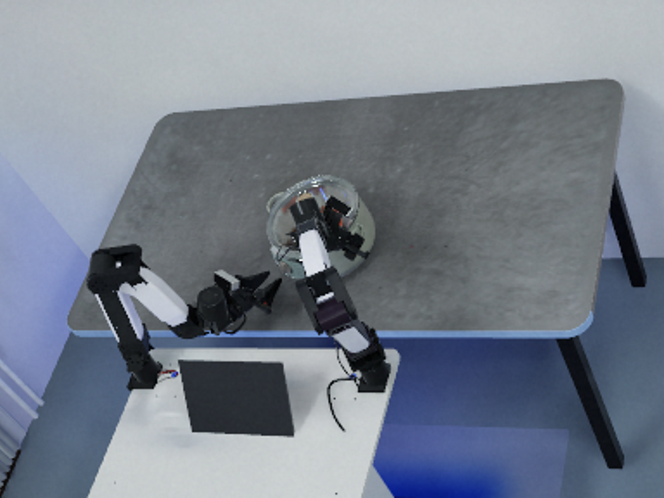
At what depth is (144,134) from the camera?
3743mm

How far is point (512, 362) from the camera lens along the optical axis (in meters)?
3.56

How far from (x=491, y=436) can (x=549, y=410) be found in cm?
17.5

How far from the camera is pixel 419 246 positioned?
2944 mm

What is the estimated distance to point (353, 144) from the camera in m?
3.25

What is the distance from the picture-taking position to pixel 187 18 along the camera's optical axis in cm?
328.4

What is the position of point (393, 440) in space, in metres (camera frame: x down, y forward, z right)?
(0.551, 3.544, 0.177)

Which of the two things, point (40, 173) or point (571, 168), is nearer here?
point (571, 168)

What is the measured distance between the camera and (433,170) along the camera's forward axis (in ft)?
10.12

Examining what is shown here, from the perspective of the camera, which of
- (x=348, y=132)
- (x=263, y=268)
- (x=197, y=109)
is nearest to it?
(x=263, y=268)

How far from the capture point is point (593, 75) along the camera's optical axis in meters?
3.08

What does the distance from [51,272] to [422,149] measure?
1646 millimetres

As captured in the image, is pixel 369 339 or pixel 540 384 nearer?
pixel 369 339

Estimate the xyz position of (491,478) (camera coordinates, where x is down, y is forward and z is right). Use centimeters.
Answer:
(62.6, 335.0, 43.7)

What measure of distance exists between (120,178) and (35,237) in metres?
0.41

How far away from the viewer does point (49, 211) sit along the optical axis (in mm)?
4230

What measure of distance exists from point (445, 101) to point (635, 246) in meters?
0.70

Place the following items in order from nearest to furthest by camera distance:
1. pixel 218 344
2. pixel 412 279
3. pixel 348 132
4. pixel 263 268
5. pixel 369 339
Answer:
pixel 369 339
pixel 412 279
pixel 263 268
pixel 348 132
pixel 218 344

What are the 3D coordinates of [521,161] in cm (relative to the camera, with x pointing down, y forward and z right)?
(-21.3, 299.5, 46.3)

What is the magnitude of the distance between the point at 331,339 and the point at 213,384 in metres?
1.14

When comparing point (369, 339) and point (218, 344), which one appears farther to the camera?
point (218, 344)

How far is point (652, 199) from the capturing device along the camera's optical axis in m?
3.40

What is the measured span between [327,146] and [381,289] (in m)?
0.55
